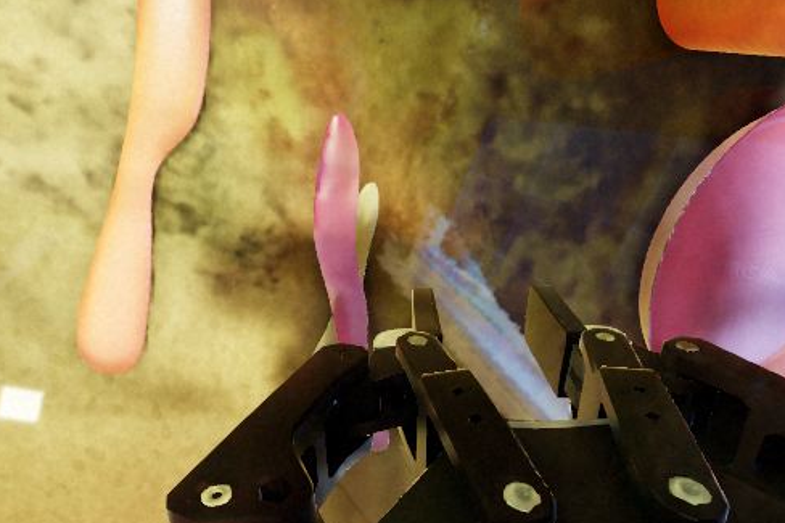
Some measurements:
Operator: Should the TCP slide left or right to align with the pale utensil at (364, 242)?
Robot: Left
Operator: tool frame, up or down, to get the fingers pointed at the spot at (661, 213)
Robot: Up
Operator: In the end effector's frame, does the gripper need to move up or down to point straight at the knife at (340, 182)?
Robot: Up
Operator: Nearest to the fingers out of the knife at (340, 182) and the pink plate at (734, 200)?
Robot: The knife
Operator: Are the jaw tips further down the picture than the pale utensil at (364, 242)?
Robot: Yes
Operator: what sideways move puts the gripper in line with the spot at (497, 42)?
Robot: Right: 1.6 cm
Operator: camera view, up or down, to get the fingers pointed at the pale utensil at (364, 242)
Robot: Up
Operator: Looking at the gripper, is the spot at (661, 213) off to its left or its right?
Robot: Right
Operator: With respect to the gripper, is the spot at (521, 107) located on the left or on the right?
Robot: Right
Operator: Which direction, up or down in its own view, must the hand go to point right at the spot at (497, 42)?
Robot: Up
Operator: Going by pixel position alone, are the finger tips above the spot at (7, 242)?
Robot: No
